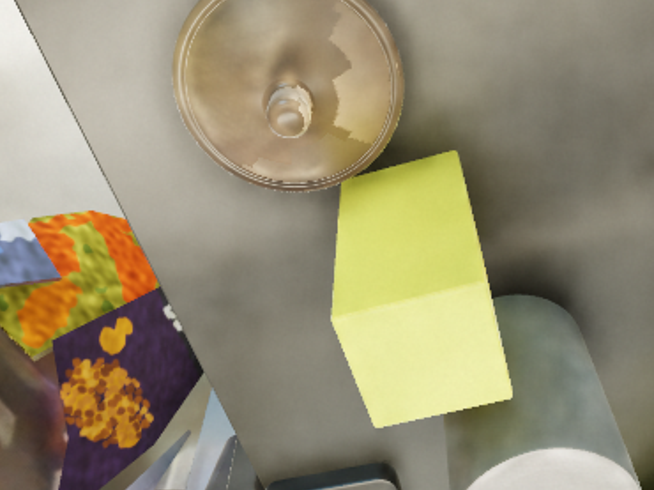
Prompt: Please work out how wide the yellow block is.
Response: ~0.030 metres.

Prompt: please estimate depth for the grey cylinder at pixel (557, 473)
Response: ~0.170 metres.

